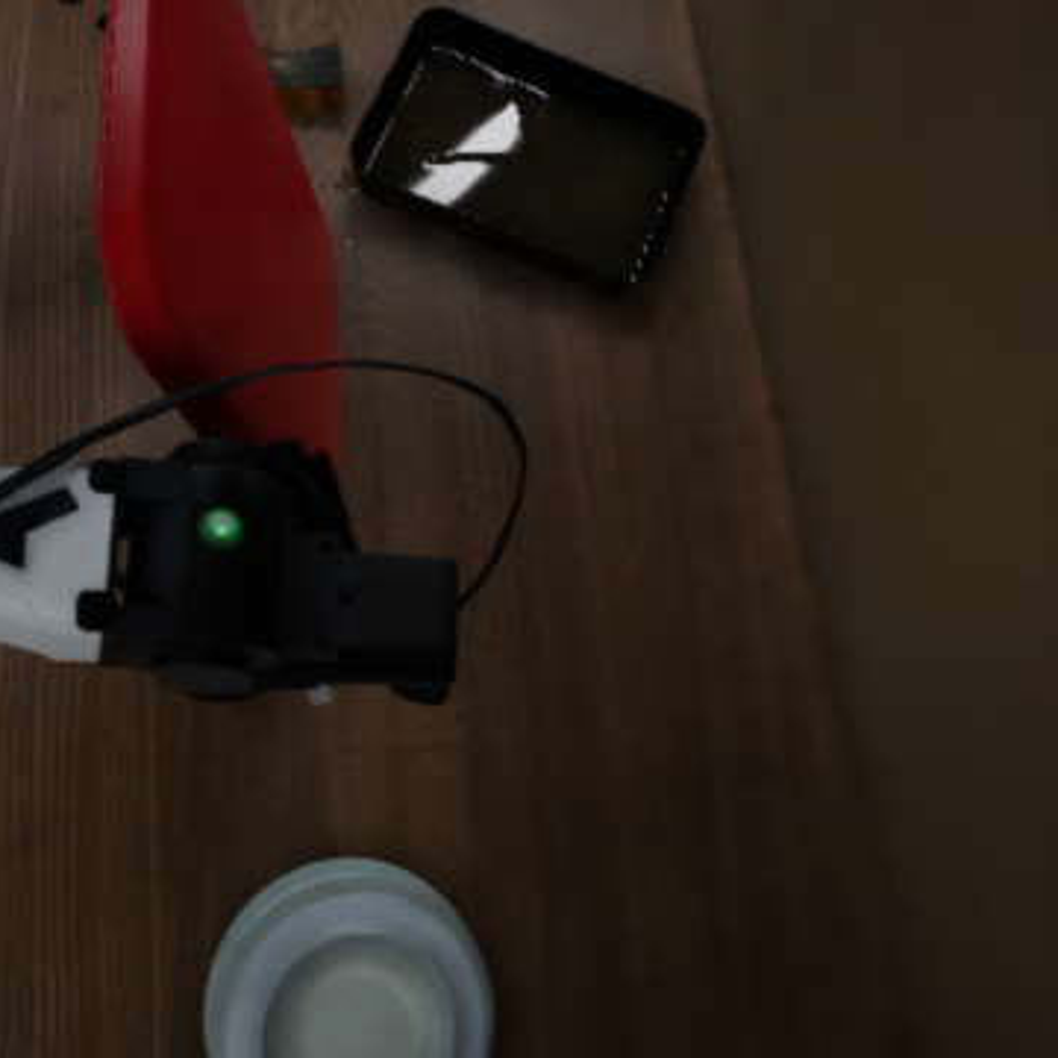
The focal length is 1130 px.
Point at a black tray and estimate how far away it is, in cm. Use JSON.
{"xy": [583, 163], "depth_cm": 97.1}
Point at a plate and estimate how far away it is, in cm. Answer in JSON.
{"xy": [298, 877], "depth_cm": 74.5}
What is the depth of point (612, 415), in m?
0.908
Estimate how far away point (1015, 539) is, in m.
0.650
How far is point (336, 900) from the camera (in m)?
0.715
